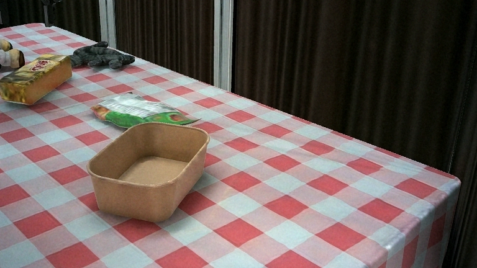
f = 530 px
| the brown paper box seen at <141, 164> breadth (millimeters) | 137 |
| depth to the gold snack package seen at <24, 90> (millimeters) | 893 |
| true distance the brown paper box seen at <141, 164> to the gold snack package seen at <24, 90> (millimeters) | 304 |
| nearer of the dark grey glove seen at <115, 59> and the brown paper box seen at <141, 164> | brown paper box |
